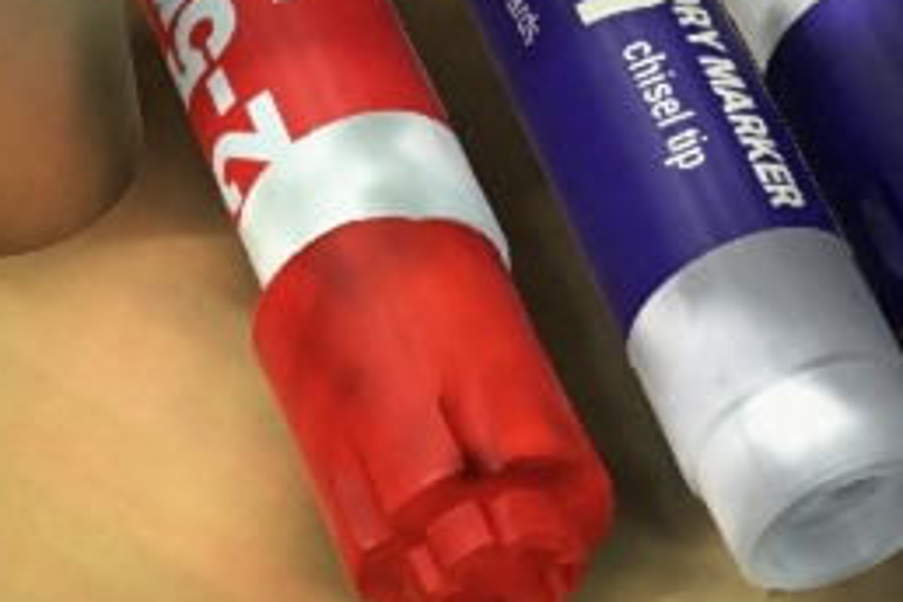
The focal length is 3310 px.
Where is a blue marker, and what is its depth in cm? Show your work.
Position in the image: (705, 334)
Edge pixels: (532, 147), (741, 43)
Size in pixels = sqrt((741 - 532)**2 + (147 - 43)**2) = 233 px
True size ~ 1.8 cm
Distance = focal length * true size / size in pixels = 3310 * 1.8 / 233 = 25.6 cm
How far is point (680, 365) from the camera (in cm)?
23.9
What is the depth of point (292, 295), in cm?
24.1
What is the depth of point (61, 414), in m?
0.256
